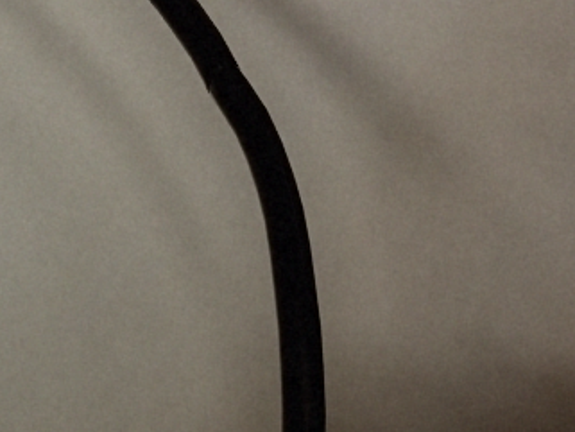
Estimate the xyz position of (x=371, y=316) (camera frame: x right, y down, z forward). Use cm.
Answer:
(1.1, 1.3, 13.4)

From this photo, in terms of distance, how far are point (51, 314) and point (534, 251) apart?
64 mm

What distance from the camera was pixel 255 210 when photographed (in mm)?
131

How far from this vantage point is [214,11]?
0.128 metres

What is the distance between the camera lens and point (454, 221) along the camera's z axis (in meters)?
0.133

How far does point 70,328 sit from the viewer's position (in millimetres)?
130

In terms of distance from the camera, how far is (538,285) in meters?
0.135

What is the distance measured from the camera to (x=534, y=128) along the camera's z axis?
0.133 metres

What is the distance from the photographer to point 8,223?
0.128m

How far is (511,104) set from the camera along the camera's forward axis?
13.2 centimetres

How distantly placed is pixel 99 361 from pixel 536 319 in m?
0.058

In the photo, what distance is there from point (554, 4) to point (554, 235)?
30 millimetres

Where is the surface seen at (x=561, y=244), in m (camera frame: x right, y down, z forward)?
(0.036, 0.004, 0.135)

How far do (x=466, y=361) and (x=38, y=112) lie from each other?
65 millimetres

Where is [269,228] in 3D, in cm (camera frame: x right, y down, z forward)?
(-0.2, 0.1, 9.1)

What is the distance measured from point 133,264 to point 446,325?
42 millimetres

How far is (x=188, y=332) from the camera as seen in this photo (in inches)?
5.18
